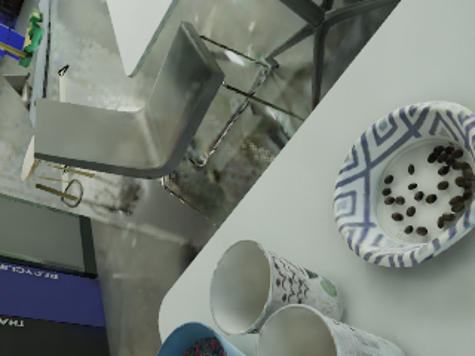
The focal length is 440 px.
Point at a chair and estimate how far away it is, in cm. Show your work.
Location: (193, 82)
Opposite edges: (144, 179), (199, 34)
Size in pixels = √((199 - 144)² + (179 - 34)²) = 155 px
Actual size ≈ 55.6 cm
Distance from the camera = focal length × actual size / size in pixels = 440 × 55.6 / 155 = 157.8 cm
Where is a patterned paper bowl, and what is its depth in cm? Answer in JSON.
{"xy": [359, 233], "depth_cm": 42.0}
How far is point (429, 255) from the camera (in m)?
0.351
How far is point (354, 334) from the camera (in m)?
0.337
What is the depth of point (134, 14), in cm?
125.8
